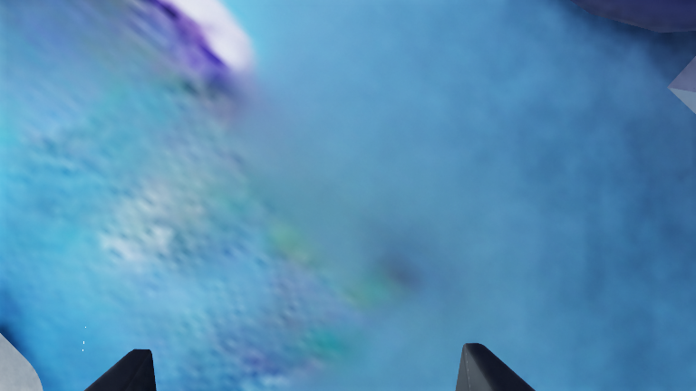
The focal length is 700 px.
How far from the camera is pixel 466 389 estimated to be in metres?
0.109

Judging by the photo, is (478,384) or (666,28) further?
(666,28)

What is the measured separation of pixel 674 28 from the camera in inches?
15.43

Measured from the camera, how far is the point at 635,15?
1.250 feet

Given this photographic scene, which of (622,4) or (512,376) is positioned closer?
(512,376)

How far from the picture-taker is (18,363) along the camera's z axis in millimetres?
549

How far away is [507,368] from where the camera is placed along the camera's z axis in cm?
10.0

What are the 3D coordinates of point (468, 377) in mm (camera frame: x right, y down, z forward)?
(18, 28, 108)

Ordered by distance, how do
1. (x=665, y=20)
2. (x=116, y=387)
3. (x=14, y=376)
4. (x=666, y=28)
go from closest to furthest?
(x=116, y=387) → (x=665, y=20) → (x=666, y=28) → (x=14, y=376)

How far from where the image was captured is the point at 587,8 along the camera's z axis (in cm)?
42.8

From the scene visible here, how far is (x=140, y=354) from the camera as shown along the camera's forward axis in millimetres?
108

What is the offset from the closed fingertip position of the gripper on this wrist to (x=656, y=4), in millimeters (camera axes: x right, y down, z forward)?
(161, -125, 237)

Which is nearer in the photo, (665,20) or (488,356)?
(488,356)

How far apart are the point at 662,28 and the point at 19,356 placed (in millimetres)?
515

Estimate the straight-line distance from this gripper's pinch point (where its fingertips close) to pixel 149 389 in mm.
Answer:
25

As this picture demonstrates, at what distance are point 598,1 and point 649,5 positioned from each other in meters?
0.037

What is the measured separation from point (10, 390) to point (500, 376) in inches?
20.41

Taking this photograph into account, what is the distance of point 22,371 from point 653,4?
50.7cm

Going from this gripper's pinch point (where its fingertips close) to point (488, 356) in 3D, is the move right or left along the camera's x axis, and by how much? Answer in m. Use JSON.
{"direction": "right", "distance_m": 0.028}

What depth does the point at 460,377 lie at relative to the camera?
11.3 cm

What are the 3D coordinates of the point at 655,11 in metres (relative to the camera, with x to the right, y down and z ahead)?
(0.158, -0.094, 0.361)

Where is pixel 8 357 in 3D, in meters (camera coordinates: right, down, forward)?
(-0.262, 0.125, 0.543)

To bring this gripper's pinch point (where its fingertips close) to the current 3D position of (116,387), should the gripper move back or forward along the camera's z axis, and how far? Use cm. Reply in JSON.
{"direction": "back", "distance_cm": 2.0}

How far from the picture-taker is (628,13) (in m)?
0.382

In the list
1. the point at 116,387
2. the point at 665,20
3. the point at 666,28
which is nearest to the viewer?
the point at 116,387

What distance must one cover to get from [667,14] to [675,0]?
0.028 m
